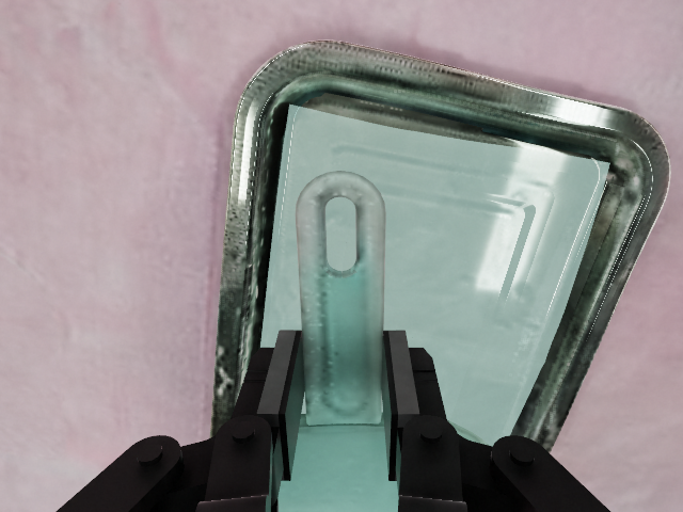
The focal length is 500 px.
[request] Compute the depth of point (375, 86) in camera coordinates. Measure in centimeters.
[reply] 19.9
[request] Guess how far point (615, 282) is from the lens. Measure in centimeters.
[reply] 23.1
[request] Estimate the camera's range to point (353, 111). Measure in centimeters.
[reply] 21.4
